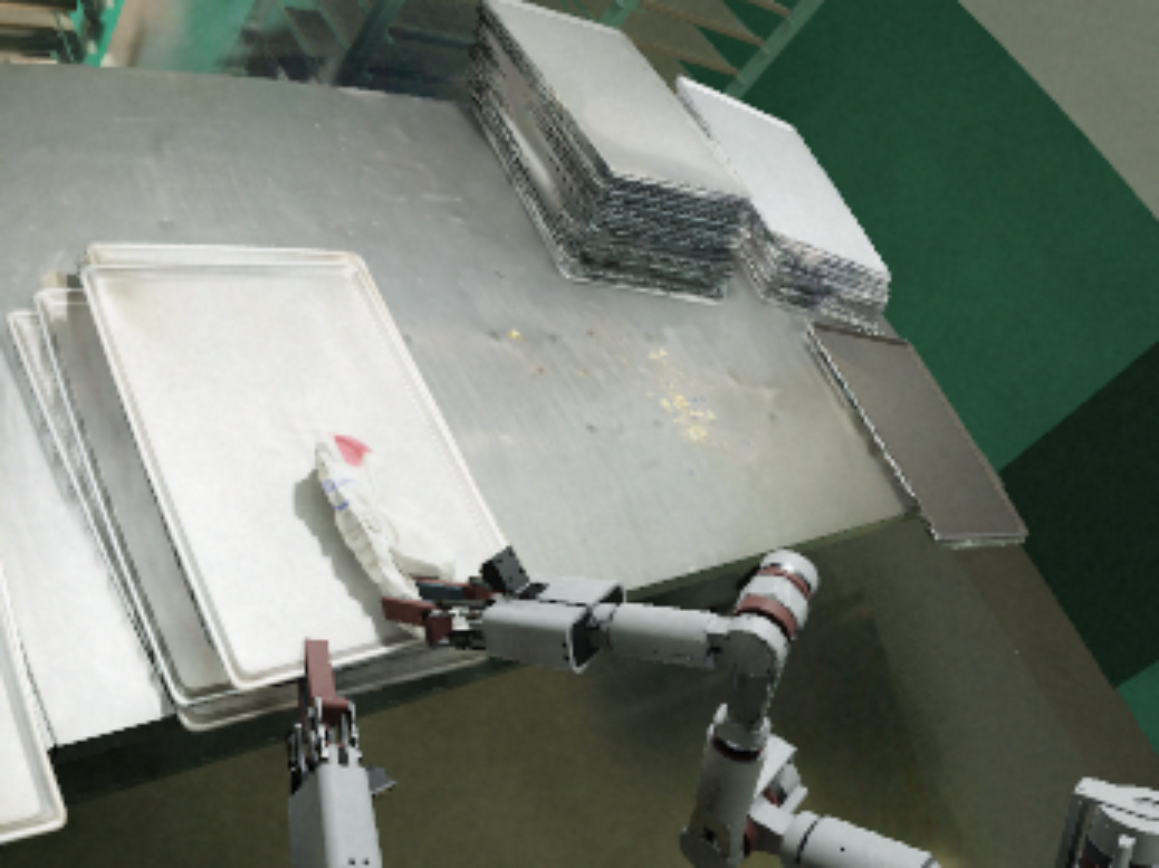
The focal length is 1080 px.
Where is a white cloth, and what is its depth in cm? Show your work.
Location: (406, 534)
Opposite edges: (315, 440), (422, 576)
Apparent span = √((422 - 315)² + (576 - 440)²) = 173 px
Actual span ≈ 15.4 cm
Distance from the camera = focal length · actual span / apparent span = 1080 · 15.4 / 173 = 96.1 cm
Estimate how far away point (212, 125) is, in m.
1.255
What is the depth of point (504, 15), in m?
1.571
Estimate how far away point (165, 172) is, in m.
1.158
